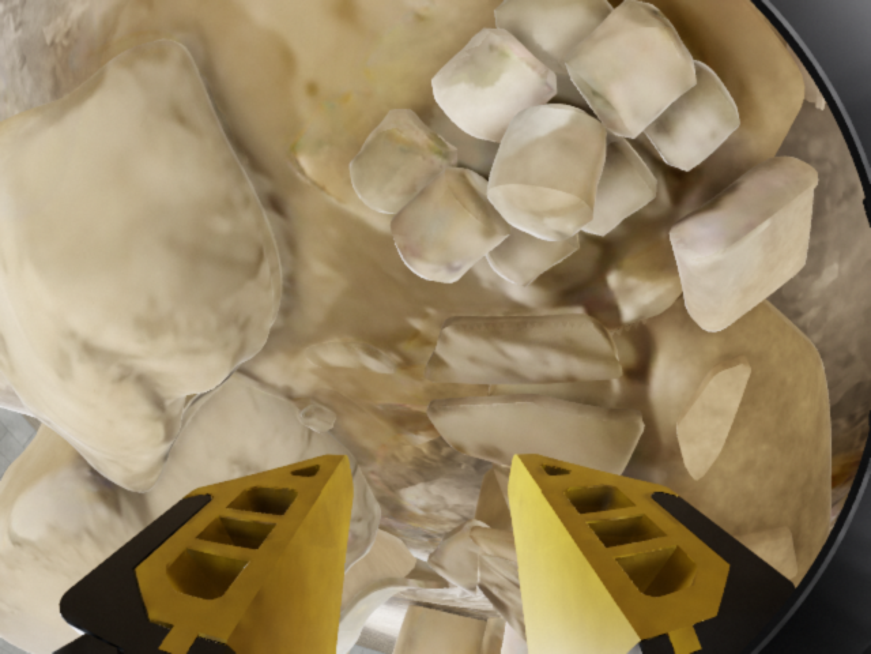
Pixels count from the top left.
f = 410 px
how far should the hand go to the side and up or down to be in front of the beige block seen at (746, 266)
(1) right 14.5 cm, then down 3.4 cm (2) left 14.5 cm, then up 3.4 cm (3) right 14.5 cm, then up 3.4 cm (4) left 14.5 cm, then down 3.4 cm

3

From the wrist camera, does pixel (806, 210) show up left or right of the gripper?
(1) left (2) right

2

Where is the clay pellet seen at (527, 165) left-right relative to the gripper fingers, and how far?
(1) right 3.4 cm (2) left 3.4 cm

1

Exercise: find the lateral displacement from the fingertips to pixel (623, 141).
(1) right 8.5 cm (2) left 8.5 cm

1

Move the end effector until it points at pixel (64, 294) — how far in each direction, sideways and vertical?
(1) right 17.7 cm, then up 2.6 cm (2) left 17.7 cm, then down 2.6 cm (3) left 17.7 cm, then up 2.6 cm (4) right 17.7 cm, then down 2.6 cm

3

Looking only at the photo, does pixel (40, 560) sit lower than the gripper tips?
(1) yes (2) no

1

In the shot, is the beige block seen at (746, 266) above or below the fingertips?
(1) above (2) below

1

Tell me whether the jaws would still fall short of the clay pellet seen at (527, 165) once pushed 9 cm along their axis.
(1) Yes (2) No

2

